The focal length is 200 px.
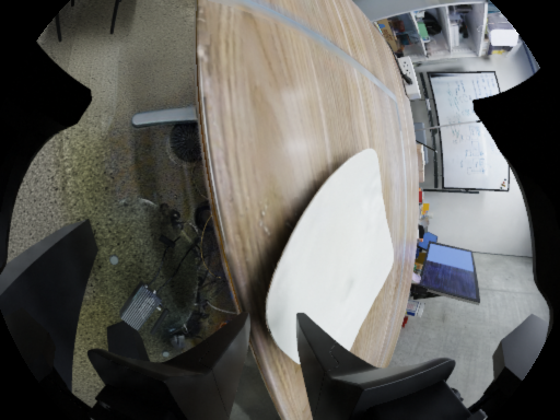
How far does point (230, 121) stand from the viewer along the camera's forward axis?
10.8 cm

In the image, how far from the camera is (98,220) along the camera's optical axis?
621mm

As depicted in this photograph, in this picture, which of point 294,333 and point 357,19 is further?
point 357,19

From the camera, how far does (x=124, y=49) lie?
0.560m

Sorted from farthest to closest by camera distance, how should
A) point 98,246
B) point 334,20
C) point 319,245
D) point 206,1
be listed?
point 98,246 > point 334,20 > point 319,245 > point 206,1

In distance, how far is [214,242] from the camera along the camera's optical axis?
40.74 inches

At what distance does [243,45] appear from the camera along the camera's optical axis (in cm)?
10.6

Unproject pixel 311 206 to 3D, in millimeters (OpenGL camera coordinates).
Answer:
(20, 2, -131)

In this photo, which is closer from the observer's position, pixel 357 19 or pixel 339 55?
pixel 339 55

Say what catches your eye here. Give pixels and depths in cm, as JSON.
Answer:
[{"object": "white power outlet box", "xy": [410, 88], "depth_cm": 47.9}, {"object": "white plate", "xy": [349, 251], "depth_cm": 20.8}]

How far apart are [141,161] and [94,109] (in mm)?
348

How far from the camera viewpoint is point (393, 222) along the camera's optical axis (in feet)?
1.161

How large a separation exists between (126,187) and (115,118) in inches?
12.49

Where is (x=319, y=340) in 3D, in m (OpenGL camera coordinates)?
(0.015, -0.050, -0.067)

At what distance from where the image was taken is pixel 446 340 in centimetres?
81.0

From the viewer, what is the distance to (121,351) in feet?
1.594

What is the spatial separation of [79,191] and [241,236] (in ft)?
2.999

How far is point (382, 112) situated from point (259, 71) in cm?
27.4
